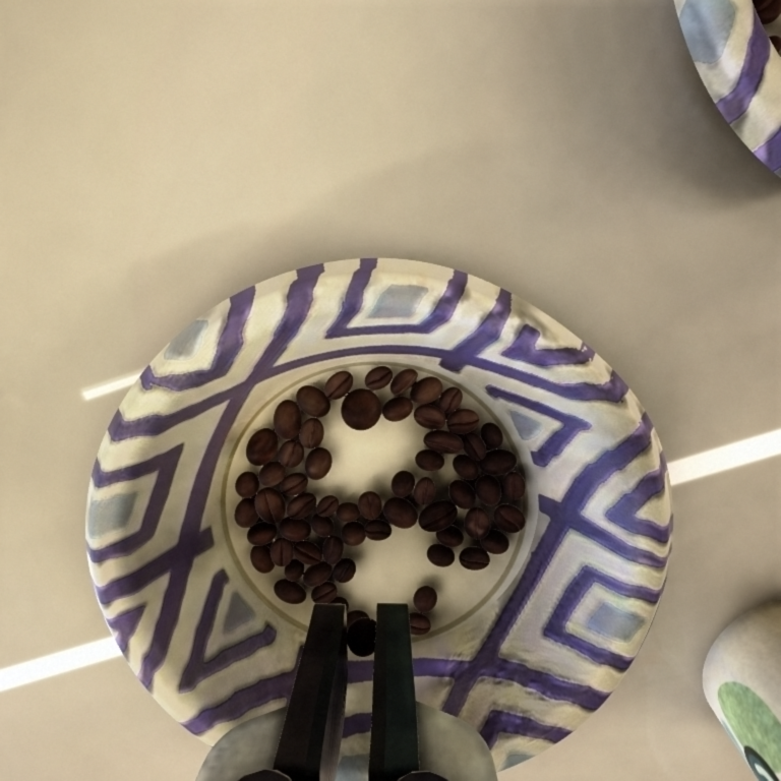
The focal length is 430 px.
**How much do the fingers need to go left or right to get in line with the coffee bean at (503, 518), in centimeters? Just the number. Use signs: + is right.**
4.2

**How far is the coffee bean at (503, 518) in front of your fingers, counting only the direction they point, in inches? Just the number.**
1.5

